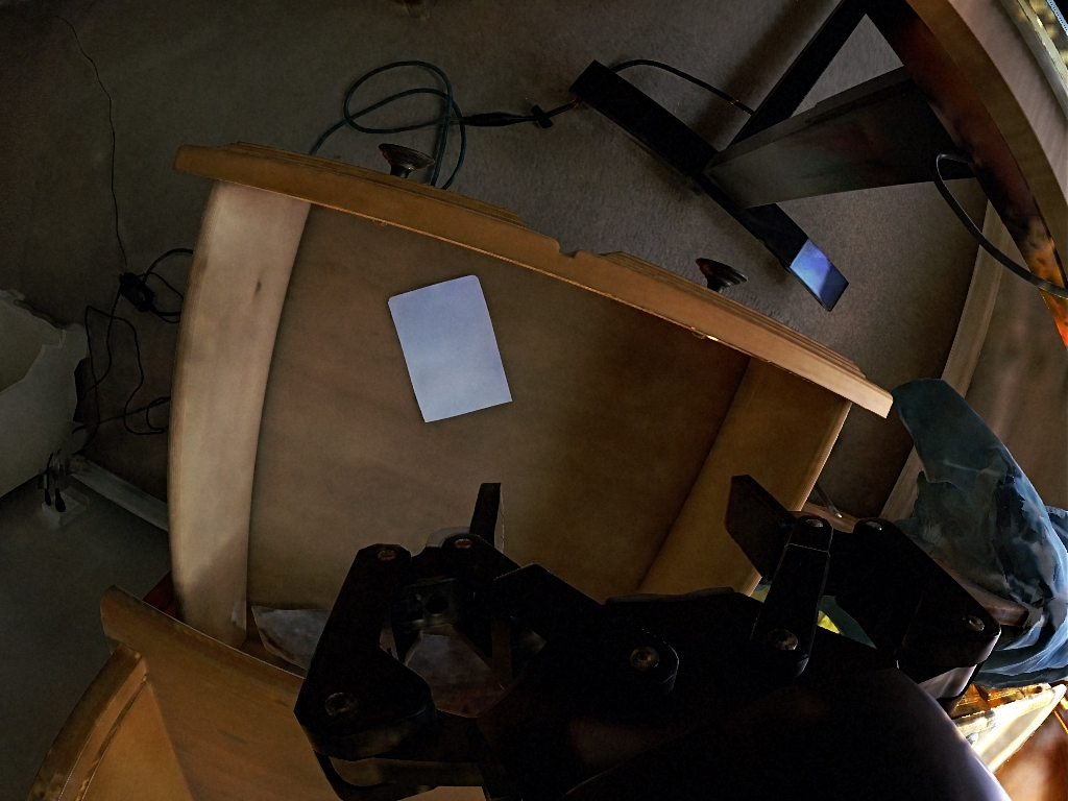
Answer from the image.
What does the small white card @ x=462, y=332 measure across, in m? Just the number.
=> 0.06
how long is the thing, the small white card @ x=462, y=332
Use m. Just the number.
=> 0.09
